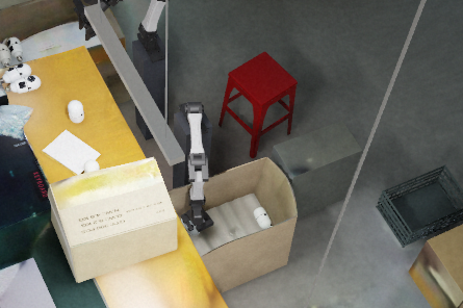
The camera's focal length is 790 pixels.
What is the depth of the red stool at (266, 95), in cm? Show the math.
Physical size ~ 40.9 cm
Endpoints: (239, 123), (289, 73)
Apparent size = sqrt((289 - 239)**2 + (123 - 73)**2) = 71 px
Distance from the camera = focal length * physical size / apparent size = 790 * 40.9 / 71 = 455.1 cm
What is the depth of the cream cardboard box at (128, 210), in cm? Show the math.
Physical size ~ 52.5 cm
Endpoints: (57, 235), (169, 197)
Apparent size = sqrt((169 - 57)**2 + (235 - 197)**2) = 118 px
Distance from the camera = focal length * physical size / apparent size = 790 * 52.5 / 118 = 351.5 cm
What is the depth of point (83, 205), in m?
3.210
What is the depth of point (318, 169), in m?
4.087
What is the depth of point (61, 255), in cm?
340.2
